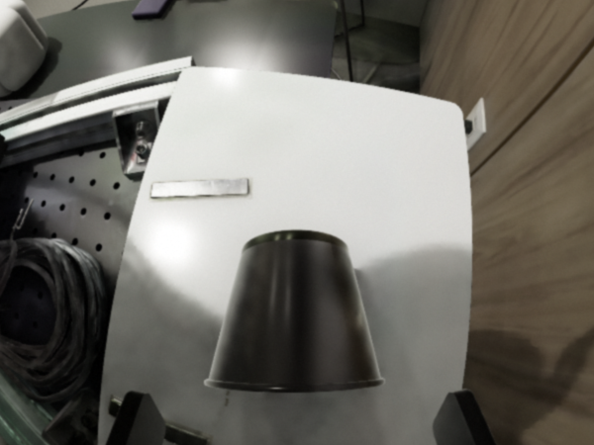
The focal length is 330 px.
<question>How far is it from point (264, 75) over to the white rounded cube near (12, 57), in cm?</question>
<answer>30.9 cm</answer>
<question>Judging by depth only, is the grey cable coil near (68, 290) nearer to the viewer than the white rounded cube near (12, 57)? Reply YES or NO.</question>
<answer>YES</answer>
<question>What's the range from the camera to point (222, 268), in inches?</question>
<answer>6.7 in</answer>
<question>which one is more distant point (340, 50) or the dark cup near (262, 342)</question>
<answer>point (340, 50)</answer>
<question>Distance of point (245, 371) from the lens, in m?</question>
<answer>0.099 m</answer>
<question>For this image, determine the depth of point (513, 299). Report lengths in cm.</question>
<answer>35.7 cm</answer>
